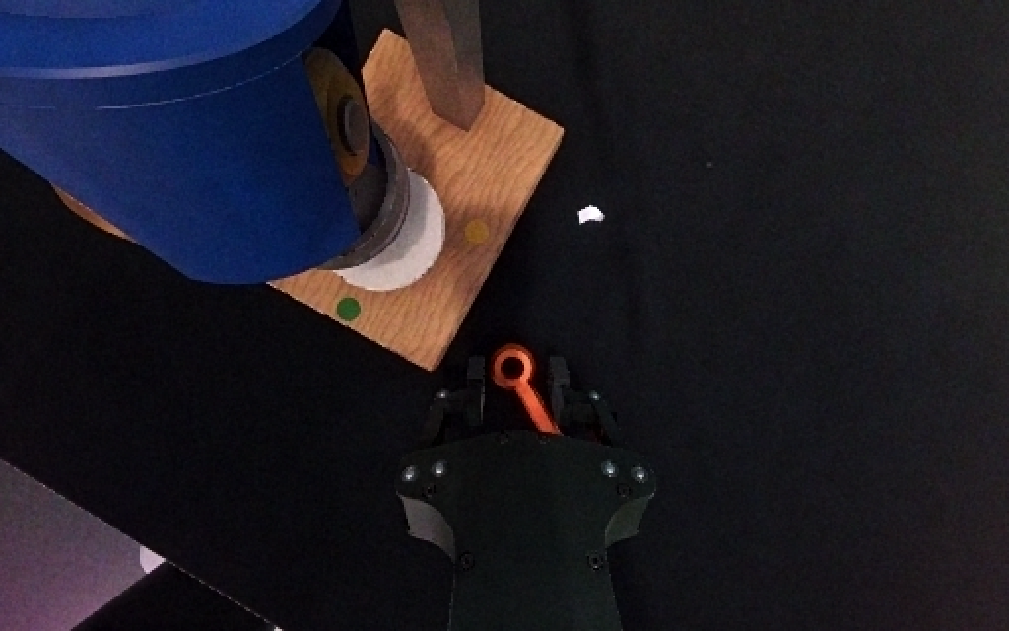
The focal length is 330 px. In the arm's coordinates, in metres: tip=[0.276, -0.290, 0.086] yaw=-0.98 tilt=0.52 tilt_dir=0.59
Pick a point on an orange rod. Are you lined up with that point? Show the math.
Orange rod: pixel (515, 350)
Spot straight below the gripper: (514, 366)
Error right in the image ≈ -0.001 m
Error up in the image ≈ 0.011 m
Image right, in the arm's axes = (cos(yaw), sin(yaw)) = (cos(-0.98), sin(-0.98)) = (0.557, -0.830)
Image up, in the arm's axes = (-sin(yaw), cos(yaw)) = (0.830, 0.557)
Move = error right × image right + error up × image up = -0.001 × (0.557, -0.830) + 0.011 × (0.830, 0.557) = (0.009, 0.007) m
New position = tip + move = (0.276, -0.290) + (0.009, 0.007) = (0.285, -0.283) m
Length of the move = √(0.009² + 0.007²) = 0.011 m
Lined up (within 0.02 m)? 0.011 < 0.02, so yes
